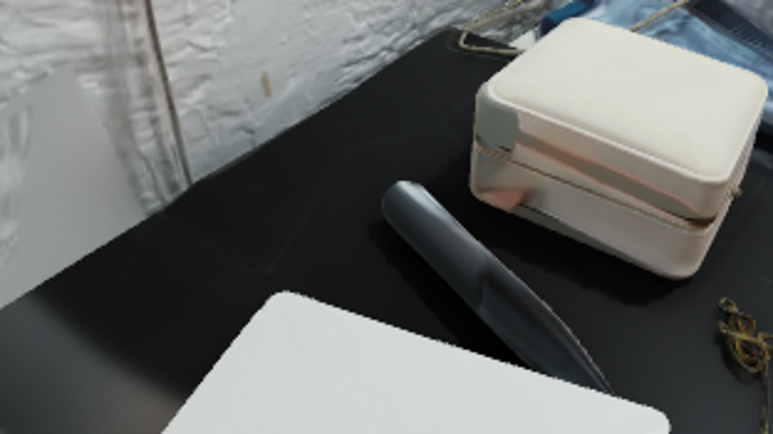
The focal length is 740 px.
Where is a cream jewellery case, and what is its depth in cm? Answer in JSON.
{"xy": [660, 157], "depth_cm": 23.9}
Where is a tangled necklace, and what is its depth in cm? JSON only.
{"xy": [739, 336], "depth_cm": 23.4}
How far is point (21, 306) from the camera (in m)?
0.242
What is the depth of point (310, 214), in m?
0.286
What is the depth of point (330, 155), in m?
0.317
